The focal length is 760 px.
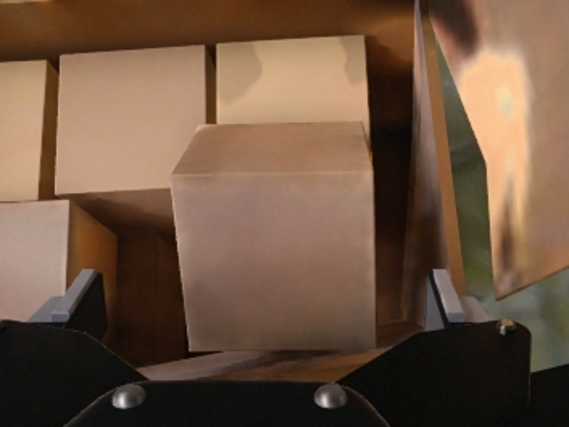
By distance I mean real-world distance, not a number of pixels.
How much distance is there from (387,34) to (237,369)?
0.459 ft

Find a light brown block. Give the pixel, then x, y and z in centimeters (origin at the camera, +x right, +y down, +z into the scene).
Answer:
[274,207], at (-0.3, -0.2, 21.6)

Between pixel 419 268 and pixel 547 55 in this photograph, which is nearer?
pixel 547 55

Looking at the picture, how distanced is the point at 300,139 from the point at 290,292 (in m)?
0.051

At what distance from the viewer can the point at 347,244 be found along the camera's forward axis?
21.8 centimetres

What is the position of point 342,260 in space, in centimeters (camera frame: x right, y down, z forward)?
(1.7, 1.4, 22.0)

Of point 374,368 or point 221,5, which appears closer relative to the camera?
point 374,368

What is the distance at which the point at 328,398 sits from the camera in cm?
11.8

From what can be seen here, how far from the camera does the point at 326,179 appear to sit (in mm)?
212

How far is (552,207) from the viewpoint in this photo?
205 mm

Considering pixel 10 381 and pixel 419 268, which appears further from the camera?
pixel 419 268

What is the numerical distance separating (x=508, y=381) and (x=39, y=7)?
0.673ft

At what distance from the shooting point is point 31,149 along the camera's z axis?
286 millimetres

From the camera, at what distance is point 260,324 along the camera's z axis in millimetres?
228

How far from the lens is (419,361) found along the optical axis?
148 millimetres

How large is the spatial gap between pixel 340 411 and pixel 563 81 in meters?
0.129

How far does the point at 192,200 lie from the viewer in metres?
0.217

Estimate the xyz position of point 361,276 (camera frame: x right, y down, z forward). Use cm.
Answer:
(2.3, 1.8, 22.1)
